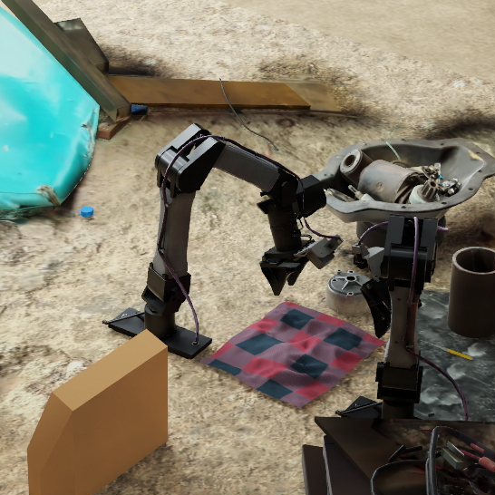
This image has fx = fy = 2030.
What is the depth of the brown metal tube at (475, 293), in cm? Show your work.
True span ~ 19.1 cm
Edge pixels: (471, 338), (480, 246)
Span in pixels = sqrt((480 - 471)**2 + (338 - 246)**2) = 92 px
Distance from the camera = focal length * true span / span in pixels = 2030 * 19.1 / 92 = 421.4 cm
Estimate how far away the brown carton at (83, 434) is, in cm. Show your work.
True span ~ 32.1 cm
Edge pixels: (28, 476), (167, 373)
Span in pixels = sqrt((167 - 28)**2 + (476 - 373)**2) = 173 px
Distance from the camera = focal length * true span / span in pixels = 2030 * 32.1 / 173 = 376.7 cm
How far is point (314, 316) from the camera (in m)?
4.252
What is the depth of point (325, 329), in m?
4.191
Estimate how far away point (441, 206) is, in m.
4.359
